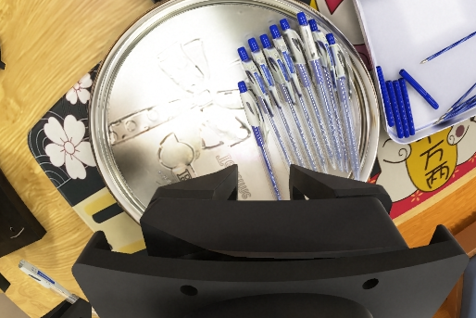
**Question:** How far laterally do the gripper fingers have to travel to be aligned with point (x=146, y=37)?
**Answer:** To line the gripper up with point (x=146, y=37), it needs to move 92 mm left.

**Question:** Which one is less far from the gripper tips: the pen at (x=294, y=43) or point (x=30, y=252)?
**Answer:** Of the pen at (x=294, y=43) and point (x=30, y=252), the one with less distance to the fingertips is the pen at (x=294, y=43).

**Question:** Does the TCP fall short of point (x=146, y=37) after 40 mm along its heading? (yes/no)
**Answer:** yes

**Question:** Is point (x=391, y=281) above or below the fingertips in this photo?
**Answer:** In the photo, point (x=391, y=281) is below the fingertips.

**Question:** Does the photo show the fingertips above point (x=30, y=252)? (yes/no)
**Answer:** Yes.

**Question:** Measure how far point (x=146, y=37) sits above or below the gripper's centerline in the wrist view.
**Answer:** Viewed through the wrist-mounted camera, point (x=146, y=37) is displaced vertically from the gripper's boresight by 78 mm up.

